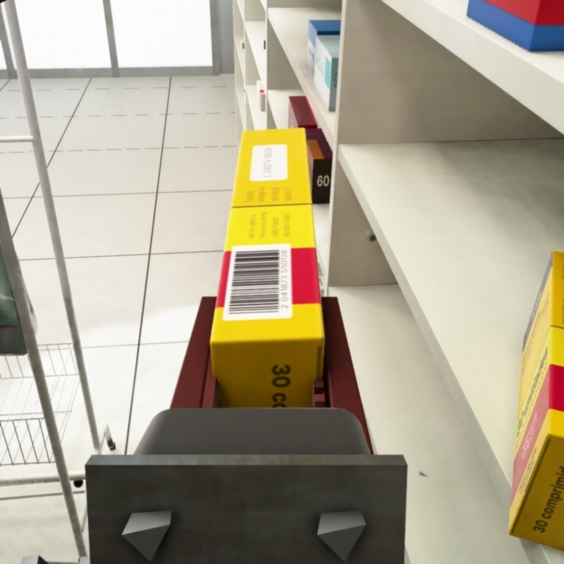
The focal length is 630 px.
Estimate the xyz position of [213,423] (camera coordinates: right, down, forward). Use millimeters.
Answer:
(-7, 15, 66)

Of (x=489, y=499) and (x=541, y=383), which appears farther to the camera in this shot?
(x=489, y=499)

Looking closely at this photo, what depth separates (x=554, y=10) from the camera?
212 mm

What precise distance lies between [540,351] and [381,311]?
13.25 inches

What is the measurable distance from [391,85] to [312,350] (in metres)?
0.43

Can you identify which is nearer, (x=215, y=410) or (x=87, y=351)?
(x=215, y=410)

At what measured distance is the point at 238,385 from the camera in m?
0.13

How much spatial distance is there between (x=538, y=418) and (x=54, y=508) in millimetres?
1465

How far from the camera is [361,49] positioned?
49.6 cm

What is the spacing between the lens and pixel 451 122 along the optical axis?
538 mm

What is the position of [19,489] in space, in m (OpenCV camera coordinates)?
(-0.627, 0.494, 1.500)

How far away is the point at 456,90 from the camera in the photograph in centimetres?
52.3

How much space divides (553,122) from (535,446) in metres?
0.10

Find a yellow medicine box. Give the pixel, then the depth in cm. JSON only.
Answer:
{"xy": [277, 231], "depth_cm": 15.9}

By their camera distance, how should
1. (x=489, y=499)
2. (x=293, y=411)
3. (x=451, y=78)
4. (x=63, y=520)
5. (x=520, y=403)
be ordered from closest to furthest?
(x=293, y=411), (x=520, y=403), (x=489, y=499), (x=451, y=78), (x=63, y=520)

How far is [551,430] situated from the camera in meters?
0.19

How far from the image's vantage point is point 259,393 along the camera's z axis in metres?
0.13

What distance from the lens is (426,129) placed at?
539mm
